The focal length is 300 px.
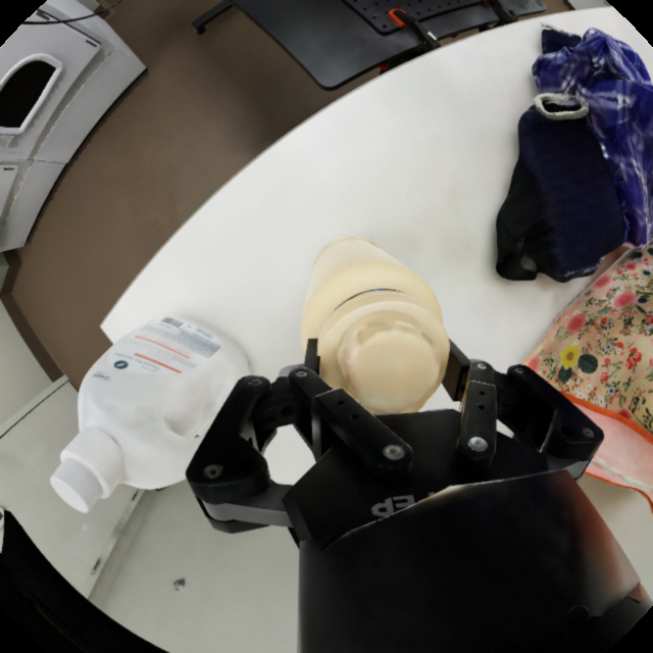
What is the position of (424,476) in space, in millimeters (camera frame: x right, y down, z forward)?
(27, 41, 71)

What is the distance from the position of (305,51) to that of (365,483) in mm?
542

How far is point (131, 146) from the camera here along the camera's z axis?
1.079m

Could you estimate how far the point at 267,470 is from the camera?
7.4 cm

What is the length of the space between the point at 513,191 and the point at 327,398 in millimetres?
402

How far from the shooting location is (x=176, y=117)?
1046 millimetres

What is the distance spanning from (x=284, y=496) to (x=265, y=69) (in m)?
1.547

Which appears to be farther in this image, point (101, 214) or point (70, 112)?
point (101, 214)

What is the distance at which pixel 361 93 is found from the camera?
0.993 ft

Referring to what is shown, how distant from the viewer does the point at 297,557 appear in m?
0.670

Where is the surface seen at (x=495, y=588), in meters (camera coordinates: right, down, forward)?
(0.022, 0.034, 0.023)

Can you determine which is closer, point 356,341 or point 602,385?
point 356,341

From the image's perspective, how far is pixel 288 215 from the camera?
14.28 inches

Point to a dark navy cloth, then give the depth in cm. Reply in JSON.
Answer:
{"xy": [589, 191], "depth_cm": 23.9}

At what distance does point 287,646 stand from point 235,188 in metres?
0.952

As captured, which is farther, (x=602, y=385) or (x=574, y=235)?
(x=574, y=235)

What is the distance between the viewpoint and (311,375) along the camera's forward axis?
118 millimetres

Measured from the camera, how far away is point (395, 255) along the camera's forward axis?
1.243 ft
